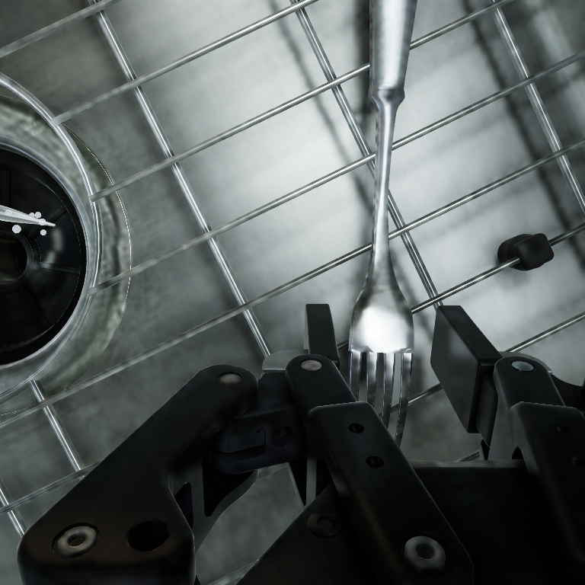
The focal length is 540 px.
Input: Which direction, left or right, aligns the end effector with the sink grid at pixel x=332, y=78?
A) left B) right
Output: A
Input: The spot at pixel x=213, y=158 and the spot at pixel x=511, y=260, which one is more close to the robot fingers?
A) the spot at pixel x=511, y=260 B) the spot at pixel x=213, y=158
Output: A
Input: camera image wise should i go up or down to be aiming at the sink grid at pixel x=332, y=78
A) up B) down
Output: A
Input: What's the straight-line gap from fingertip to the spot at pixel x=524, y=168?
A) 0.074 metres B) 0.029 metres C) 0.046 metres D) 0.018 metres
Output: A
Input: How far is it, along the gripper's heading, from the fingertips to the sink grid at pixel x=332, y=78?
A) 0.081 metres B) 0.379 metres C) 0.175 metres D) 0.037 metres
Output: D
